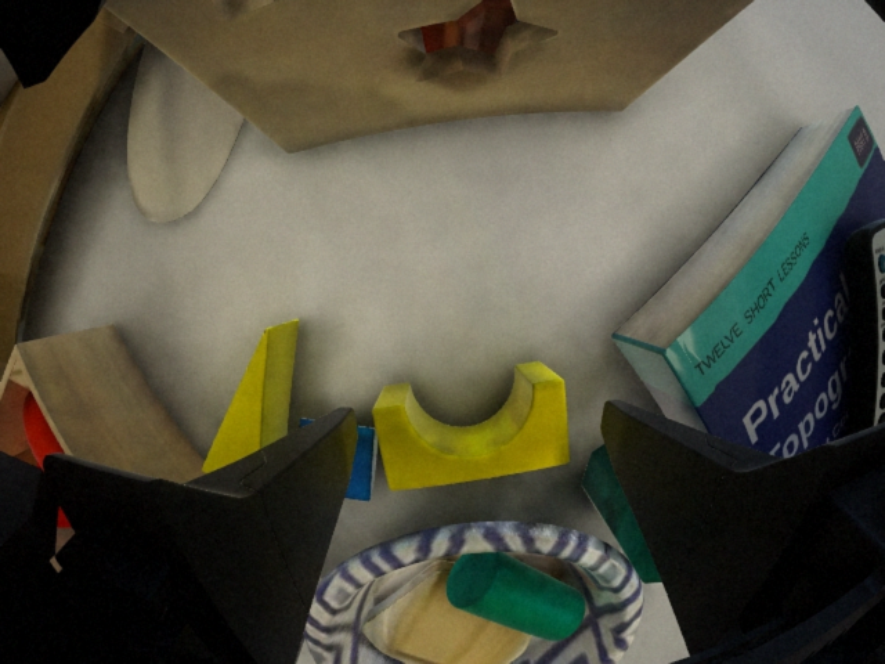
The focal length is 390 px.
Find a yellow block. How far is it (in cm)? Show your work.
Pixel: (527, 418)
Edge pixels: (379, 441), (566, 411)
Apparent size = sqrt((566 - 379)^2 + (441 - 411)^2) = 189 px
Real size ≈ 6.0 cm
Distance from the camera = focal length * real size / apparent size = 390 * 6.0 / 189 = 12.4 cm
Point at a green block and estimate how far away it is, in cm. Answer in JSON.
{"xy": [515, 603], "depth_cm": 12.2}
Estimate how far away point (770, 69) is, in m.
0.128
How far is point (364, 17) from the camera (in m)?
0.064
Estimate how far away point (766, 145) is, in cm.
13.4
